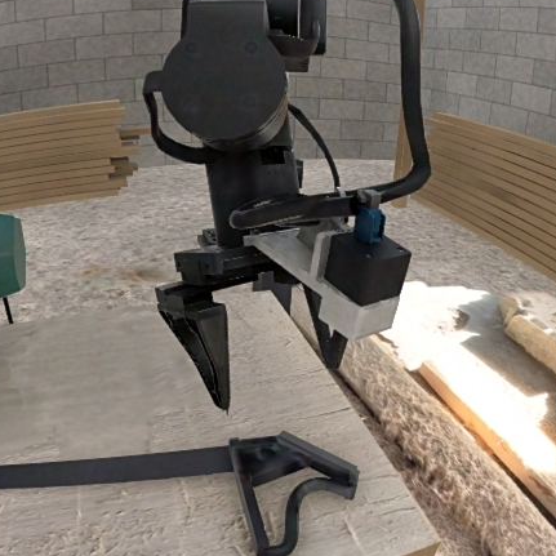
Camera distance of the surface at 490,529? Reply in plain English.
I'd estimate 97.7 centimeters.

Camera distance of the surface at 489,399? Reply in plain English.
I'd estimate 144.7 centimeters.

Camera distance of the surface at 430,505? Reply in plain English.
I'd estimate 110.4 centimeters.

